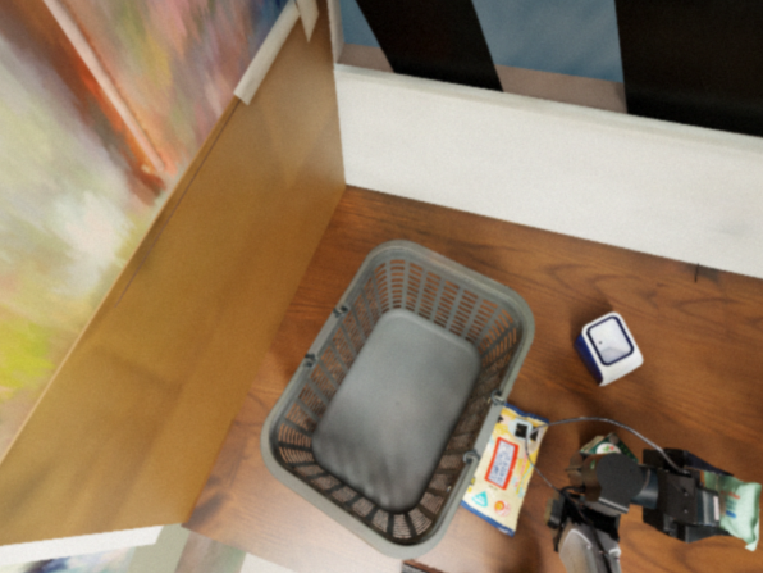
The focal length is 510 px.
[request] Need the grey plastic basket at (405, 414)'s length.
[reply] 0.439m
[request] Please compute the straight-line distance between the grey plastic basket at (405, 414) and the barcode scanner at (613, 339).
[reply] 0.438m
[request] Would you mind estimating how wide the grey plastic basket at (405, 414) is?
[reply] 0.305m
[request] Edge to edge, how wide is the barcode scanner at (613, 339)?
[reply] 0.103m
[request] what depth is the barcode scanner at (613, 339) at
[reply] 1.010m
